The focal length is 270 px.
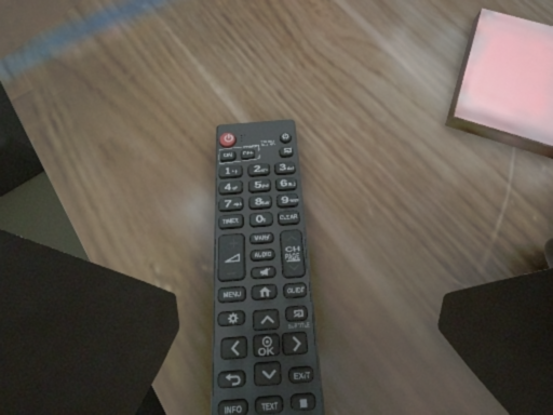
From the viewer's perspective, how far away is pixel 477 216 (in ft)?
0.458

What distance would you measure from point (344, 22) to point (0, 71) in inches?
9.02

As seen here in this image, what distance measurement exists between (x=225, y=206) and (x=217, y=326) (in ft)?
0.170

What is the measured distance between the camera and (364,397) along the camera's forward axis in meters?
0.118

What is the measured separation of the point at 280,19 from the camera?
0.182 metres

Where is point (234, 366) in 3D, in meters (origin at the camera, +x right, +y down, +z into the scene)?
(-0.016, 0.062, 0.104)

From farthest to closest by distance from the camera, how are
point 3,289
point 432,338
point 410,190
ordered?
point 410,190 → point 432,338 → point 3,289

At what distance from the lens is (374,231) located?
13.9 cm

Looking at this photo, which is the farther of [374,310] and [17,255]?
[374,310]

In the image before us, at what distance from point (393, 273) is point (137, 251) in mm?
131

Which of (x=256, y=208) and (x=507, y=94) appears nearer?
(x=256, y=208)

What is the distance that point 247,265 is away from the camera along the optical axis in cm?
11.8

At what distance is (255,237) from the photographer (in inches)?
4.73

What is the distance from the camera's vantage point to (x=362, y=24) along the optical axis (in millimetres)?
179

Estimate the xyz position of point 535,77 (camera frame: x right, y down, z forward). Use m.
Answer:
(0.150, -0.075, 0.154)

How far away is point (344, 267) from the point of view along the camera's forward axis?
0.439 feet

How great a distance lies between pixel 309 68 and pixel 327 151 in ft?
0.195
